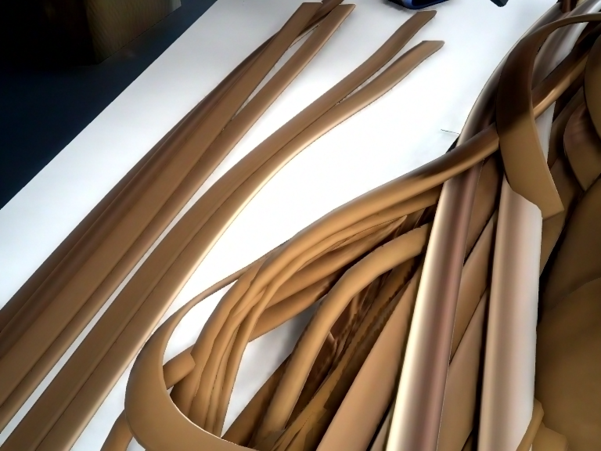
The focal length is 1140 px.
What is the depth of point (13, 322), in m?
0.60
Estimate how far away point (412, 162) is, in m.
0.74
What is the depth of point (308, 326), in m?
0.49
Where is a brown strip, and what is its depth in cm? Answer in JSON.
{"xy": [159, 260], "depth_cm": 64.5}
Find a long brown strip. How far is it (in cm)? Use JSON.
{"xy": [456, 156], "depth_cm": 51.7}
